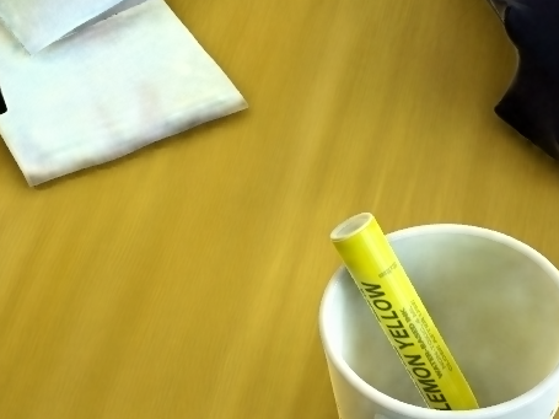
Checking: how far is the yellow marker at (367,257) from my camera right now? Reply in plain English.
Its depth is about 62.4 cm.
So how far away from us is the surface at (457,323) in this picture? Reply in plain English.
About 67.9 cm.
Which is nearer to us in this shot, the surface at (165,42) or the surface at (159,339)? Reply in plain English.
I'd say the surface at (159,339).
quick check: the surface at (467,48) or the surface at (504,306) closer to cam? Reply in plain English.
The nearer one is the surface at (504,306).
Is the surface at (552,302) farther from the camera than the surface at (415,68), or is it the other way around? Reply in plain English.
That's the surface at (415,68).
